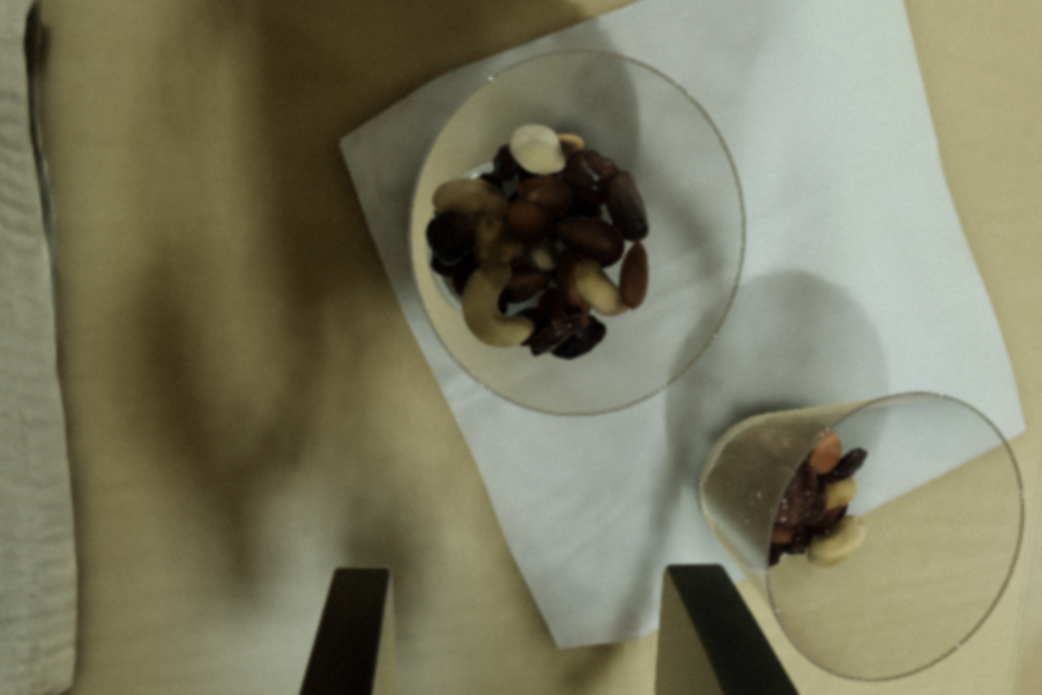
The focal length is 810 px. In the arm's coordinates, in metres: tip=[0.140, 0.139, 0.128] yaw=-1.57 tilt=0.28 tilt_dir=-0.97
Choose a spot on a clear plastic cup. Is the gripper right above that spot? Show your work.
Clear plastic cup: at (912, 498)
Spot straight below the gripper: (370, 417)
Error right in the picture ≈ 0.182 m
Error up in the picture ≈ -0.029 m
Picture right, in the arm's axes = (cos(yaw), sin(yaw)) = (cos(-1.57), sin(-1.57)) = (0.001, -1.000)
Picture up, in the arm's axes = (-sin(yaw), cos(yaw)) = (1.000, 0.001)
Move = error right * picture right + error up * picture up = 0.182 * (0.001, -1.000) + (-0.029) * (1.000, 0.001) = (-0.029, -0.182) m
Goal = tip + move = (0.140, 0.139) + (-0.029, -0.182) = (0.111, -0.043) m
Length of the move = sqrt((-0.029)^2 + (-0.182)^2) = 0.184 m
Lined up (within 0.02 m)? 0.184 >= 0.02, so no
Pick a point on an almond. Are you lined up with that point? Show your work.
Almond: at (633, 281)
Spot straight below the gripper: (370, 417)
Error right in the picture ≈ 0.070 m
Error up in the picture ≈ 0.045 m
Picture right, in the arm's axes = (cos(yaw), sin(yaw)) = (cos(-1.57), sin(-1.57)) = (0.001, -1.000)
Picture up, in the arm's axes = (-sin(yaw), cos(yaw)) = (1.000, 0.001)
Move = error right * picture right + error up * picture up = 0.070 * (0.001, -1.000) + 0.045 * (1.000, 0.001) = (0.045, -0.070) m
Goal = tip + move = (0.140, 0.139) + (0.045, -0.070) = (0.185, 0.069) m
Length of the move = sqrt(0.045^2 + (-0.070)^2) = 0.083 m
Lined up (within 0.02 m)? 0.083 >= 0.02, so no
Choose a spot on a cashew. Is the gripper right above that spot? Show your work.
Cashew: at (475, 313)
Spot straight below the gripper: (370, 417)
Error right in the picture ≈ 0.025 m
Error up in the picture ≈ 0.036 m
Picture right, in the arm's axes = (cos(yaw), sin(yaw)) = (cos(-1.57), sin(-1.57)) = (0.001, -1.000)
Picture up, in the arm's axes = (-sin(yaw), cos(yaw)) = (1.000, 0.001)
Move = error right * picture right + error up * picture up = 0.025 * (0.001, -1.000) + 0.036 * (1.000, 0.001) = (0.036, -0.025) m
Goal = tip + move = (0.140, 0.139) + (0.036, -0.025) = (0.176, 0.114) m
Length of the move = sqrt(0.036^2 + (-0.025)^2) = 0.044 m
Lined up (within 0.02 m)? 0.044 >= 0.02, so no
